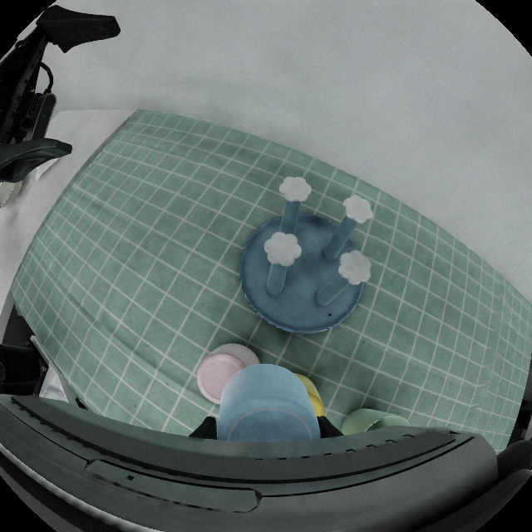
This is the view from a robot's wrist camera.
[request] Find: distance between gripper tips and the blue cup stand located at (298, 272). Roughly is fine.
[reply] I'd put it at 0.23 metres.
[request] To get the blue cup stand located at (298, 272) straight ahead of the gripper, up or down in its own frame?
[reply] It's up in the gripper's frame.
